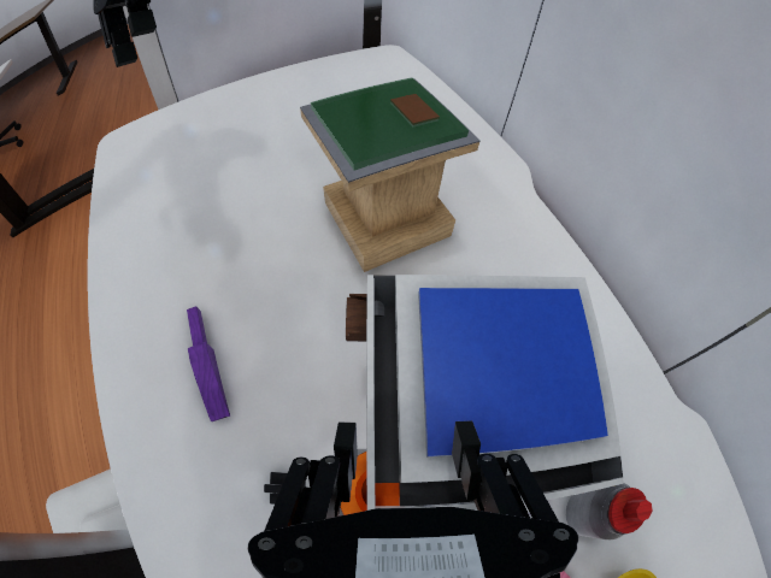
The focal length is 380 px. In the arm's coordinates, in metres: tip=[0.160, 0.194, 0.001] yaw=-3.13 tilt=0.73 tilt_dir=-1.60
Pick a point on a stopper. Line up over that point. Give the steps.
Stopper: at (625, 506)
Spot straight below the gripper: (398, 449)
Gap right in the image: about 0.182 m
Gap up in the image: about -0.059 m
Image right, in the arm's axes = (cos(yaw), sin(yaw)) = (cos(-3.13), sin(-3.13)) = (-1.000, -0.012)
Image up, in the arm's axes = (-sin(yaw), cos(yaw)) = (0.012, -1.000)
Move = gap right * image right + gap up * image up = 0.182 * (-1.000, -0.012) + (-0.059) * (0.012, -1.000) = (-0.183, 0.057) m
Goal = tip + move = (0.160, 0.194) + (-0.183, 0.057) = (-0.023, 0.251) m
Distance to move = sqrt((-0.183)^2 + 0.057^2) = 0.192 m
Lined up before moving (within 0.02 m)? 0.192 >= 0.02, so no
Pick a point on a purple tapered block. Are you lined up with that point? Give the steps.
Purple tapered block: at (196, 353)
Spot straight below the gripper: (398, 449)
Gap right in the image: about -0.177 m
Gap up in the image: about 0.085 m
Image right, in the arm's axes = (cos(yaw), sin(yaw)) = (cos(-3.13), sin(-3.13)) = (-1.000, -0.012)
Image up, in the arm's axes = (-sin(yaw), cos(yaw)) = (0.012, -1.000)
Move = gap right * image right + gap up * image up = -0.177 * (-1.000, -0.012) + 0.085 * (0.012, -1.000) = (0.178, -0.083) m
Goal = tip + move = (0.160, 0.194) + (0.178, -0.083) = (0.338, 0.111) m
Distance to move = sqrt(0.178^2 + (-0.083)^2) = 0.196 m
Lined up (within 0.02 m)? 0.196 >= 0.02, so no
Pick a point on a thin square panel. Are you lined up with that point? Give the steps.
Thin square panel: at (507, 377)
Spot straight below the gripper: (398, 449)
Gap right in the image: about 0.058 m
Gap up in the image: about 0.034 m
Image right, in the arm's axes = (cos(yaw), sin(yaw)) = (cos(-3.13), sin(-3.13)) = (-1.000, -0.012)
Image up, in the arm's axes = (-sin(yaw), cos(yaw)) = (0.012, -1.000)
Move = gap right * image right + gap up * image up = 0.058 * (-1.000, -0.012) + 0.034 * (0.012, -1.000) = (-0.058, -0.035) m
Goal = tip + move = (0.160, 0.194) + (-0.058, -0.035) = (0.102, 0.159) m
Distance to move = sqrt((-0.058)^2 + (-0.035)^2) = 0.068 m
Lined up (within 0.02 m)? 0.068 >= 0.02, so no
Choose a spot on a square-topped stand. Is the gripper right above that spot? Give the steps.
Square-topped stand: at (378, 206)
Spot straight below the gripper: (398, 449)
Gap right in the image: about -0.011 m
Gap up in the image: about 0.214 m
Image right, in the arm's axes = (cos(yaw), sin(yaw)) = (cos(-3.13), sin(-3.13)) = (-1.000, -0.012)
Image up, in the arm's axes = (-sin(yaw), cos(yaw)) = (0.012, -1.000)
Move = gap right * image right + gap up * image up = -0.011 * (-1.000, -0.012) + 0.214 * (0.012, -1.000) = (0.014, -0.214) m
Goal = tip + move = (0.160, 0.194) + (0.014, -0.214) = (0.174, -0.020) m
Distance to move = sqrt(0.014^2 + (-0.214)^2) = 0.214 m
Lined up (within 0.02 m)? 0.214 >= 0.02, so no
